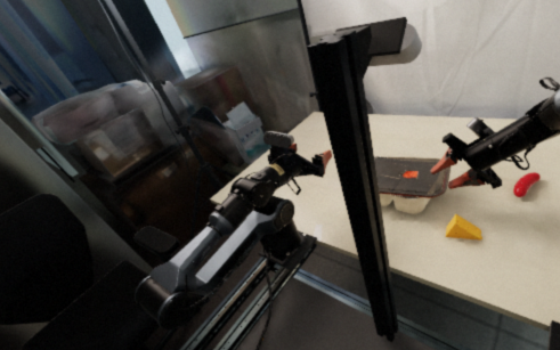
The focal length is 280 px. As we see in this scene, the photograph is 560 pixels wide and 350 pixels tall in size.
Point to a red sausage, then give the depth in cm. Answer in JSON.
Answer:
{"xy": [518, 189], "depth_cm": 60.5}

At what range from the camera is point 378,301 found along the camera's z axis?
1.404 feet

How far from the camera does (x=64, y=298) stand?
4.060 feet

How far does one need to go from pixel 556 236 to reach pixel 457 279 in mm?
228

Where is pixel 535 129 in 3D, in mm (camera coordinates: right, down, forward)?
(461, -82, 458)

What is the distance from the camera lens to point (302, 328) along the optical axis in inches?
22.02

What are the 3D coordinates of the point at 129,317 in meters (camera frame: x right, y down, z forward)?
(-0.553, 0.537, 1.068)

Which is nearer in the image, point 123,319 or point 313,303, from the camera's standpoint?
point 313,303

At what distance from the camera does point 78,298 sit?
1.265 m

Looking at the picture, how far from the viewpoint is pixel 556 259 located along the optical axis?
477 mm

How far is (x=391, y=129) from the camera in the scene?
3.469 feet

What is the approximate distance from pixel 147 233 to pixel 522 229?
4.126 feet

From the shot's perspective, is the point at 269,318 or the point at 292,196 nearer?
the point at 269,318

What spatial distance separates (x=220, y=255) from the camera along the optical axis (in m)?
0.573

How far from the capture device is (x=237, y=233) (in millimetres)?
607

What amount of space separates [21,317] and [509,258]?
1.631 m

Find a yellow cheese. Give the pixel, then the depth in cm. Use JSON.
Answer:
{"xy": [459, 226], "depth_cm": 56.4}

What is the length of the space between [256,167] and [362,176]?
0.902m

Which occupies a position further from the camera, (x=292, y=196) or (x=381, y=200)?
(x=292, y=196)
